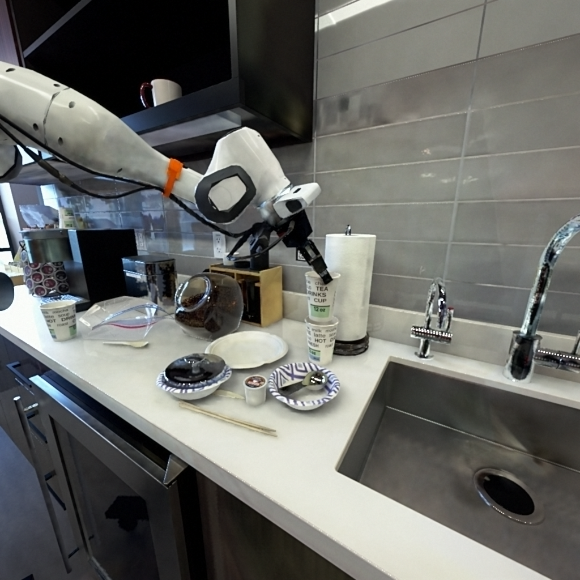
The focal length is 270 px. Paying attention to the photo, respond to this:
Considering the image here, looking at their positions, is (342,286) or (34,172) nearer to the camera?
(342,286)

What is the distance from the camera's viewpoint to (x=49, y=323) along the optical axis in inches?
31.34

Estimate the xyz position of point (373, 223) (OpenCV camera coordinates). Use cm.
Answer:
(25.2, -20.1, 80.0)

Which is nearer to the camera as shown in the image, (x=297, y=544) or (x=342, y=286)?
(x=297, y=544)

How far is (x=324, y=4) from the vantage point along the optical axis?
2.433 feet

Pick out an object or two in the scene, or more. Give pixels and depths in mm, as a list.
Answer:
- clear zip bag (126, 310): 842 mm
- white plate (275, 348): 775 mm
- metal paper towel holder (340, 343): 741 mm

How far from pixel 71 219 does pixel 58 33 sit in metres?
0.783

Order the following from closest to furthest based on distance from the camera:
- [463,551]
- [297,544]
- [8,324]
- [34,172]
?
[463,551] → [297,544] → [8,324] → [34,172]

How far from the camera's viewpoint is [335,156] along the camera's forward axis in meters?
0.816

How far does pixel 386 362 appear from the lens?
706 mm

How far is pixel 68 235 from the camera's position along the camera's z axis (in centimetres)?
108.1

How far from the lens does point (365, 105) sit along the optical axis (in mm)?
744

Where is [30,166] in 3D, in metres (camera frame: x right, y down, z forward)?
(-1.216, -0.577, 1.243)

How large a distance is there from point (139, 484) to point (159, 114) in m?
0.837

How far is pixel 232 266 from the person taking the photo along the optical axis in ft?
3.345

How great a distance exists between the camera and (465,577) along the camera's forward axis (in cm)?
28.1

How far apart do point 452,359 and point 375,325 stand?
0.731 feet

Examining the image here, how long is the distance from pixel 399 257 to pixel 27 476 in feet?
6.486
